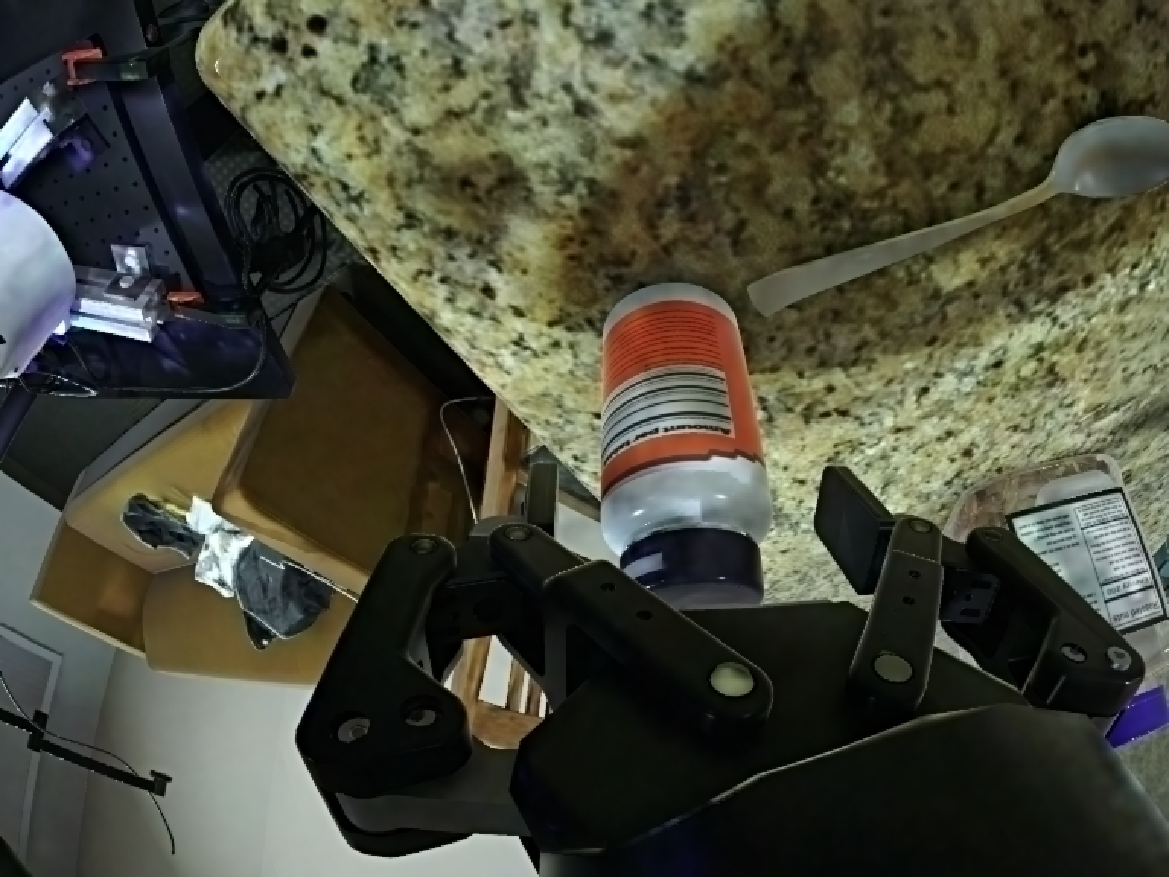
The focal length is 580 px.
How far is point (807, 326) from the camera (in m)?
0.207
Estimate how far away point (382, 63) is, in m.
0.130
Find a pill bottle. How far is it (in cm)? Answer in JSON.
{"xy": [682, 449], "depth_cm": 15.2}
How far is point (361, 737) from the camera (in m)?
0.064
